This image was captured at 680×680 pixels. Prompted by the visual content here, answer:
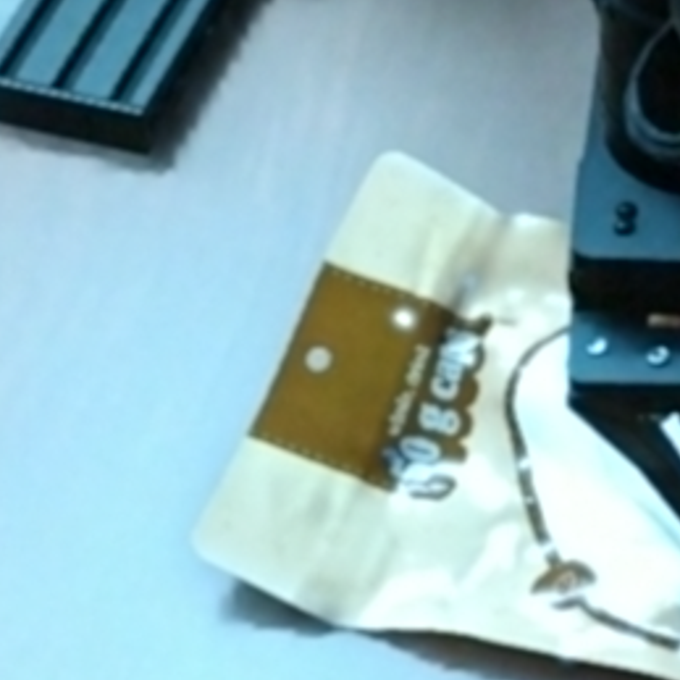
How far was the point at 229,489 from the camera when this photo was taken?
1121 mm

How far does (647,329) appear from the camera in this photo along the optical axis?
98.4cm

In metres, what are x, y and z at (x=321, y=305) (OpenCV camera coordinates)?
(-0.005, -0.010, 1.149)

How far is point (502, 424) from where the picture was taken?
3.730 feet

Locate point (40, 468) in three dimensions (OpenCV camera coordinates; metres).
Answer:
(-0.089, 0.038, 1.160)

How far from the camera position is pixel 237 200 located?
4.043ft

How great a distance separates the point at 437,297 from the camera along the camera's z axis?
45.39 inches

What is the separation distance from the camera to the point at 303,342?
1144 mm

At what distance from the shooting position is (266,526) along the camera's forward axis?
1.116 meters

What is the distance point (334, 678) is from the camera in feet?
3.598

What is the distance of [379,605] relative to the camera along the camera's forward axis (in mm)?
1108
